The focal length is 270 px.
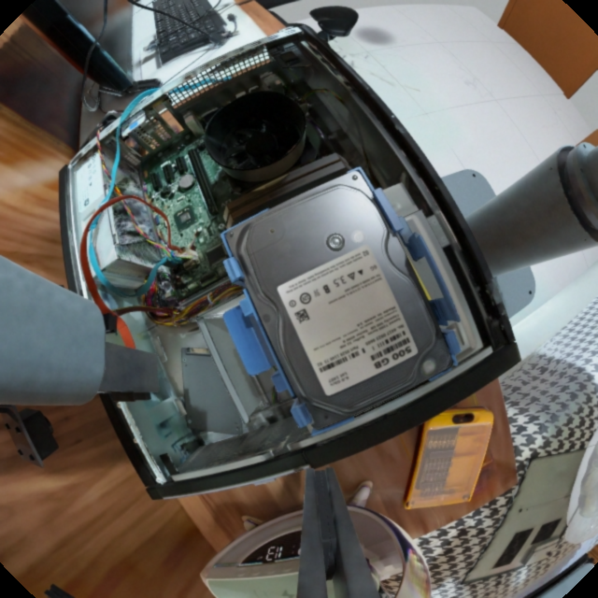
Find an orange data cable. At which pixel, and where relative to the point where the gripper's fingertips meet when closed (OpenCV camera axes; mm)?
(84,264), offset (-152, -122, 24)

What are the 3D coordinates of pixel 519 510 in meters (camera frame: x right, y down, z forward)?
(0.490, 0.470, 0.334)

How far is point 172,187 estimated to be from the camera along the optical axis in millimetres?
309

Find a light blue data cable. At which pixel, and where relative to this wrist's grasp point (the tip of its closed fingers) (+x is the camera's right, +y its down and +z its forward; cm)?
(110, 286), offset (-18.9, -11.1, 10.0)

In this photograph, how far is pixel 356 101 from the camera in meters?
0.205

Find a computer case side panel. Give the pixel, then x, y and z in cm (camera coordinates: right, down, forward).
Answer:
[529,498], at (50.7, 43.9, 33.4)

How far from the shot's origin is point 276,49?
9.04 inches

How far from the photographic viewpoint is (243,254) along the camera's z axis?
0.178 m

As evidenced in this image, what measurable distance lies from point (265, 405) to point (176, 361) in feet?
0.416

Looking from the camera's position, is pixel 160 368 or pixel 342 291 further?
pixel 160 368

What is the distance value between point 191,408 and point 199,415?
0.013m

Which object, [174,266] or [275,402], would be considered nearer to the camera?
[275,402]

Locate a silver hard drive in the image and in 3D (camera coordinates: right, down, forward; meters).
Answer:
[370, 305], at (0.043, 0.004, 0.163)

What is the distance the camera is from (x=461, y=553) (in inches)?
13.27

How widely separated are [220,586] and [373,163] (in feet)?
1.615

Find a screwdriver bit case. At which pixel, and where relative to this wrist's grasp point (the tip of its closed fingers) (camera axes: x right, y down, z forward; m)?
(454, 447), offset (0.164, 0.067, 0.125)

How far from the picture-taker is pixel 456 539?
1.128 feet

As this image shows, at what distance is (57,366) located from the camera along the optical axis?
0.060 metres

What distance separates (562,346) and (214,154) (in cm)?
92.0

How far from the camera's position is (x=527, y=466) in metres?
0.339

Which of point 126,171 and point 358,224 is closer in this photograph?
point 358,224

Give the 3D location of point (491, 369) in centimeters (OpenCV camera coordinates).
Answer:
(14.7, 5.4, 17.0)
